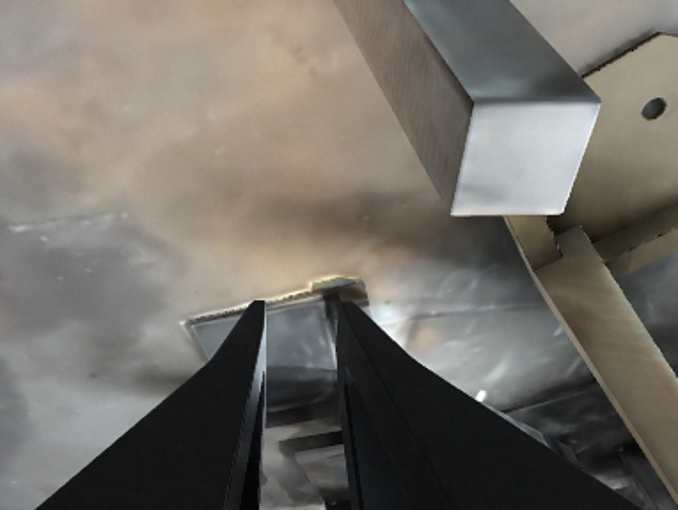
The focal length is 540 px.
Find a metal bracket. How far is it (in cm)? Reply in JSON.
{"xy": [526, 111], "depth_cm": 6.7}
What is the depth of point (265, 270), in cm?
32.2
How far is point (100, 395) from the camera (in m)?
0.387
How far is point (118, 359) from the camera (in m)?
0.366
